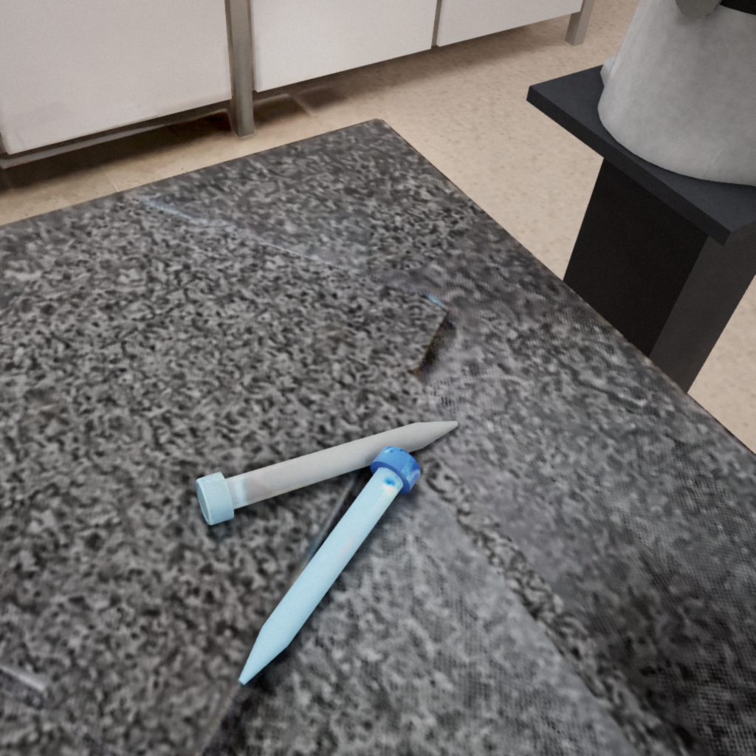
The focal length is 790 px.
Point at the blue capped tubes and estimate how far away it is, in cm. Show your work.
Position in the image: (327, 560)
Opposite edges: (261, 669), (407, 452)
Apparent span = sqrt((407 - 261)**2 + (669 - 452)**2) = 262 px
True span ~ 11.3 cm
Distance from the camera = focal length * true span / apparent span = 790 * 11.3 / 262 = 34.1 cm
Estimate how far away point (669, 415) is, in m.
0.420
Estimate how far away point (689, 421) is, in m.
0.418
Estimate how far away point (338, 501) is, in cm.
37.0
